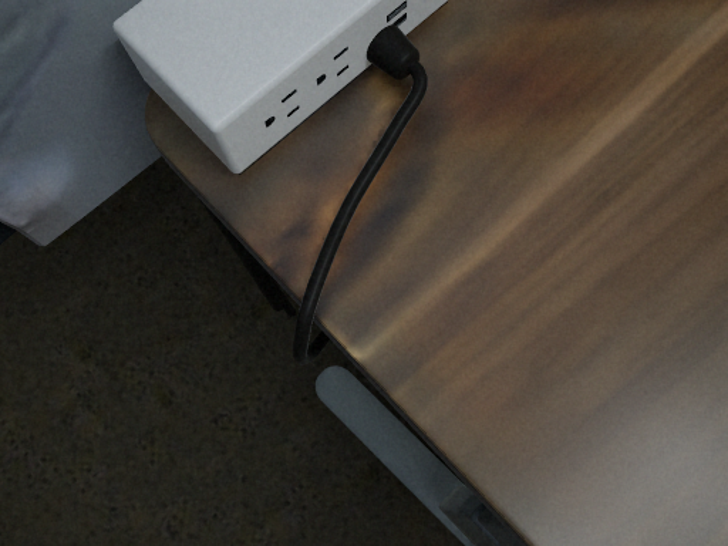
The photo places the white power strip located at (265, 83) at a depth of 28.7cm.
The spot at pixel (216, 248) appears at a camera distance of 123.3cm.
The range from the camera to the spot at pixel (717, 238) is 31.5cm.
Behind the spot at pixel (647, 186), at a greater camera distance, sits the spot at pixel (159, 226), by 92.5cm.
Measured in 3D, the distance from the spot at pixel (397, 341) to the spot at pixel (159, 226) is 101.7cm.
